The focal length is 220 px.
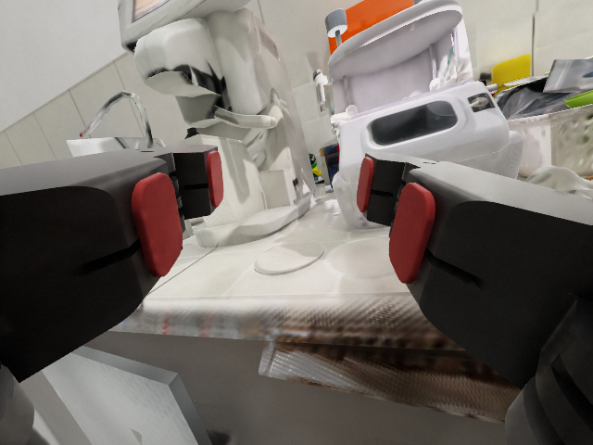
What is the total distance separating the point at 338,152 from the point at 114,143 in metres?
0.47

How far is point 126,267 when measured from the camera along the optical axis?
0.06 metres

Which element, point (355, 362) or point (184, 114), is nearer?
point (355, 362)

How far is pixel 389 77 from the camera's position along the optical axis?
0.33 m

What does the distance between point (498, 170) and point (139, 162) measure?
0.26 metres

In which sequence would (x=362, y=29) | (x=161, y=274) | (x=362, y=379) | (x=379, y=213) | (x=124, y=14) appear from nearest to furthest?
1. (x=161, y=274)
2. (x=379, y=213)
3. (x=362, y=379)
4. (x=124, y=14)
5. (x=362, y=29)

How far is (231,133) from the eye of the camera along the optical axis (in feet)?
1.28

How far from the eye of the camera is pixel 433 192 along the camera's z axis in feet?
0.22

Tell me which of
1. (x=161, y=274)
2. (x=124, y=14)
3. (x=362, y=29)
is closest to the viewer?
(x=161, y=274)

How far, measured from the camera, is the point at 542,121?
0.25 metres

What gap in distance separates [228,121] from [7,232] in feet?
1.07

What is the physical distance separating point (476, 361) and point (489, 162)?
0.517 feet

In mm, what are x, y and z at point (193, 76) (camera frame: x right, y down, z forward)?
(-124, -175, 266)

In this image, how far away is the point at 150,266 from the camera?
71 mm

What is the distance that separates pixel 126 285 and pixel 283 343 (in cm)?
15.5

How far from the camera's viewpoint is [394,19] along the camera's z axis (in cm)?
23.8

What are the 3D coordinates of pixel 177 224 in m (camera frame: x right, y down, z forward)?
(-0.049, 0.001, 0.090)

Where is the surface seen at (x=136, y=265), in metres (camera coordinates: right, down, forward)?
(-0.047, 0.013, 0.066)

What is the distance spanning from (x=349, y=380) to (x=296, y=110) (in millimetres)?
462

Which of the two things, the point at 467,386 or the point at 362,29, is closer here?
the point at 467,386

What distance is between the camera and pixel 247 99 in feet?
1.10

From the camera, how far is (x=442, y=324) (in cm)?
6.6
